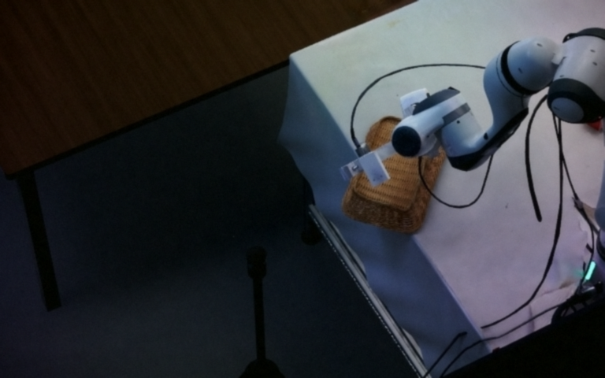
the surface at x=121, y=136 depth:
18 feet.
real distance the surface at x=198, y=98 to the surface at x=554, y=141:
3 feet.
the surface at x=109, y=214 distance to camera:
18 feet.
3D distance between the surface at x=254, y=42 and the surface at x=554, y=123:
4 feet.
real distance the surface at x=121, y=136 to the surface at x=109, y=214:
1 foot.
